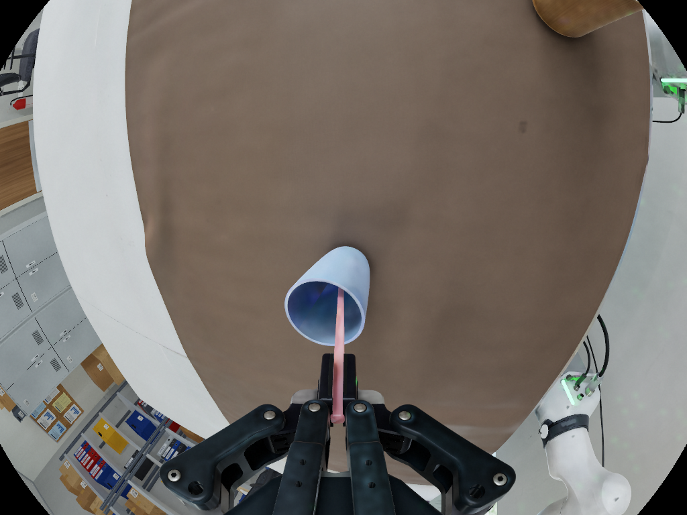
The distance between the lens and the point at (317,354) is 43.2 centimetres.
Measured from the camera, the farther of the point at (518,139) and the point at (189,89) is the point at (189,89).
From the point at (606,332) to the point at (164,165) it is 94.5 centimetres.
